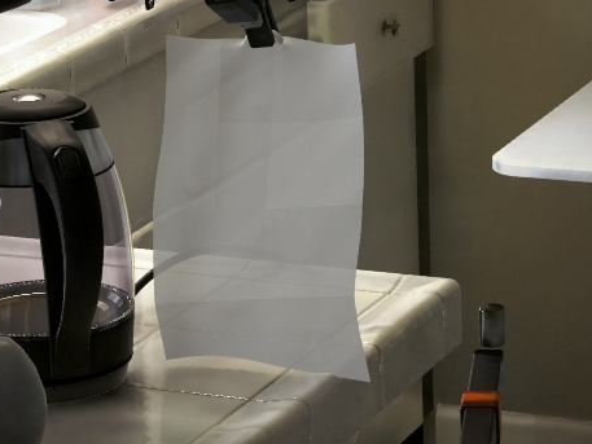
Operator: Need to know if point (99, 1) is further from the camera than the black kettle stand at (109, 381).
(1) Yes (2) No
Robot: (1) Yes
Operator: How much further from the camera does point (123, 61) appear to be than point (162, 440)?
(1) 2 ft (2) 1 ft (3) 5 ft
Robot: (3) 5 ft
Operator: Tell me the distance from the viewpoint to the glass electric kettle at (62, 263).
(1) 4 ft (2) 9 ft (3) 36 ft (4) 18 ft
Robot: (2) 9 ft
Operator: Need depth of point (75, 233) from the camera.
(1) 8 ft (2) 5 ft
Robot: (1) 8 ft
